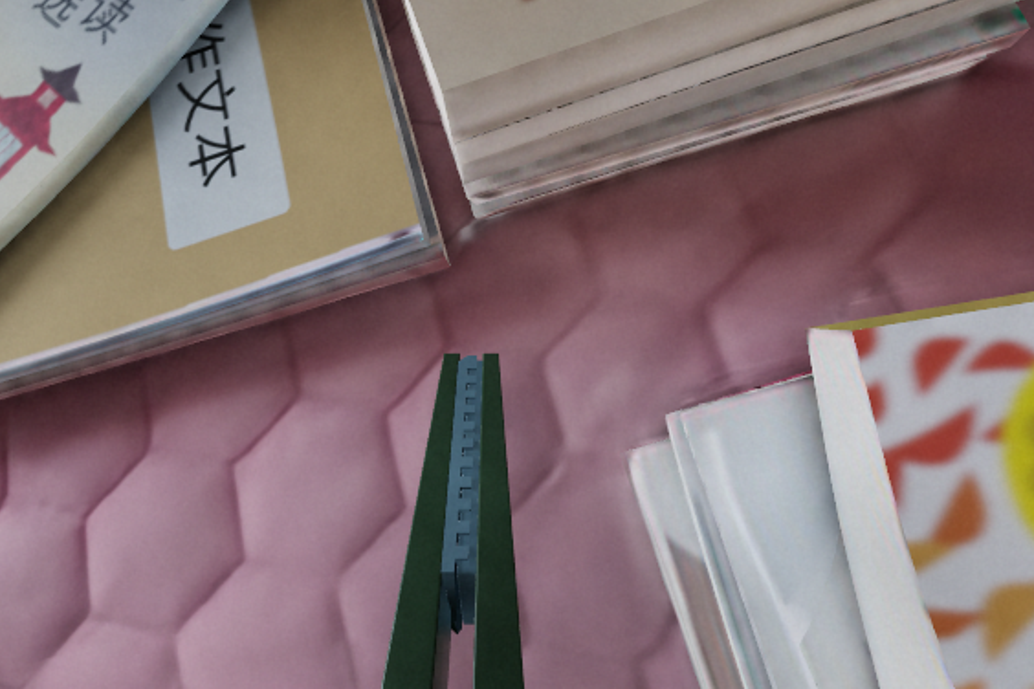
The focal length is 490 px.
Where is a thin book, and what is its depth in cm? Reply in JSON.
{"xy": [670, 546], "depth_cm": 17.3}
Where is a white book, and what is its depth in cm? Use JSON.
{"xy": [763, 523], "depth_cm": 15.8}
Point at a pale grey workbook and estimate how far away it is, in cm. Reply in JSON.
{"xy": [829, 656], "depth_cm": 14.9}
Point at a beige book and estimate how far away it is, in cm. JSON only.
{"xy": [512, 132], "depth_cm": 15.5}
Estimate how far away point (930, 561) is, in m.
0.13
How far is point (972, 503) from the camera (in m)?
0.13
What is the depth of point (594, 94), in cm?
14.9
